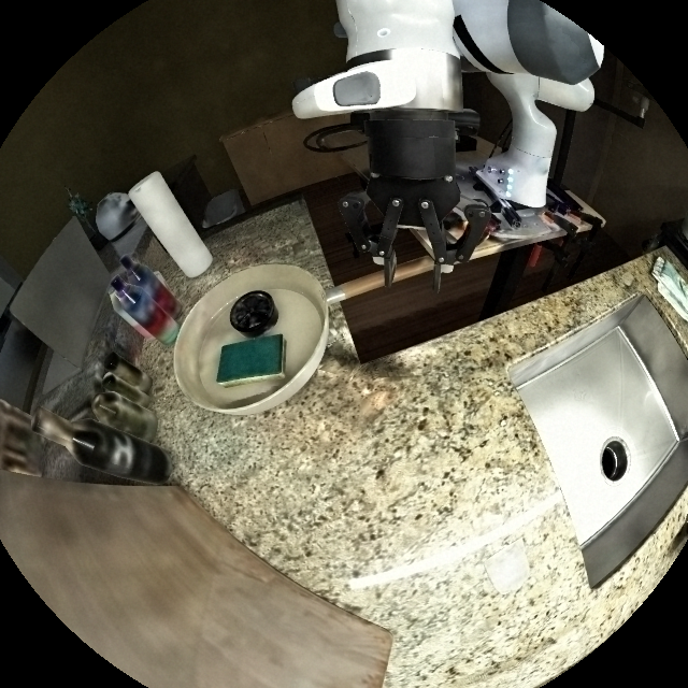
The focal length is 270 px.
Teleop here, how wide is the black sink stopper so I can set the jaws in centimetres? 8.5 centimetres
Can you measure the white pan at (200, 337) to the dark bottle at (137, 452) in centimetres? 25.6 centimetres
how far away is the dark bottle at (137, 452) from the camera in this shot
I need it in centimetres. 29.5 centimetres
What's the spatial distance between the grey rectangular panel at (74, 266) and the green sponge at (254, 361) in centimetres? 46.8 centimetres
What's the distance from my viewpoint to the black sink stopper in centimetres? 44.6 centimetres
